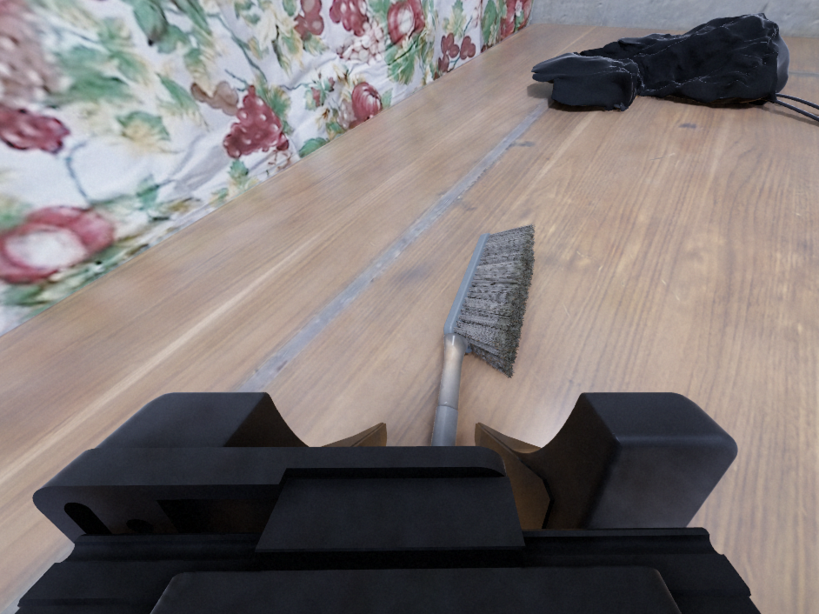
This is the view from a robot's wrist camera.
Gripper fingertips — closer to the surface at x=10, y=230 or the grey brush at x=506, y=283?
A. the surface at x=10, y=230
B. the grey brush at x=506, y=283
B
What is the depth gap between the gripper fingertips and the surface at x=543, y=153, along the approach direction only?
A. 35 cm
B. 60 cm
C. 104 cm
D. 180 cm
A
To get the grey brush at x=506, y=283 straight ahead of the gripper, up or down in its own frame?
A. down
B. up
B
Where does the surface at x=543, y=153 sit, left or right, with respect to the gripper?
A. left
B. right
B
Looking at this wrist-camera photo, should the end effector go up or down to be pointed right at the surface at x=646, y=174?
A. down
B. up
B
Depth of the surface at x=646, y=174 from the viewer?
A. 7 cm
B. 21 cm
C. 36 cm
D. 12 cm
C
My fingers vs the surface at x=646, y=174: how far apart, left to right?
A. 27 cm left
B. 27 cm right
B
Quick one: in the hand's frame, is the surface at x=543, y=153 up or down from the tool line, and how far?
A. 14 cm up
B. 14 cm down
A
